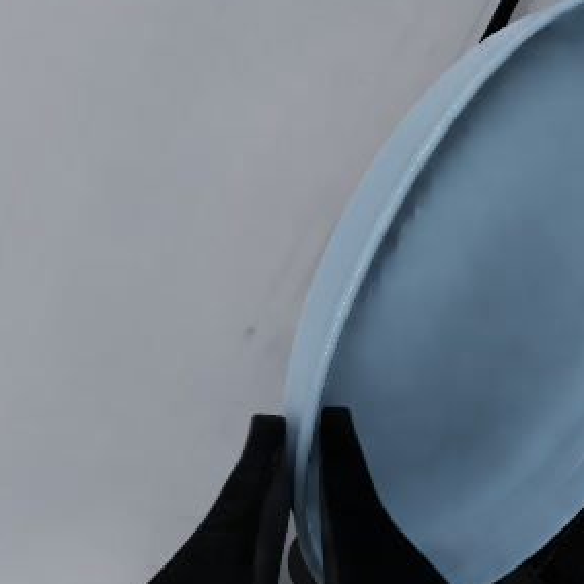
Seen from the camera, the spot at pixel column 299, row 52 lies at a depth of 38.4 cm.
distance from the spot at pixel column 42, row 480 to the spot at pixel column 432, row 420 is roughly 39.4 cm
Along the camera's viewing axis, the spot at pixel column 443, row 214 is 12.8 cm out.
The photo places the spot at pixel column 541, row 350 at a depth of 17.4 cm.
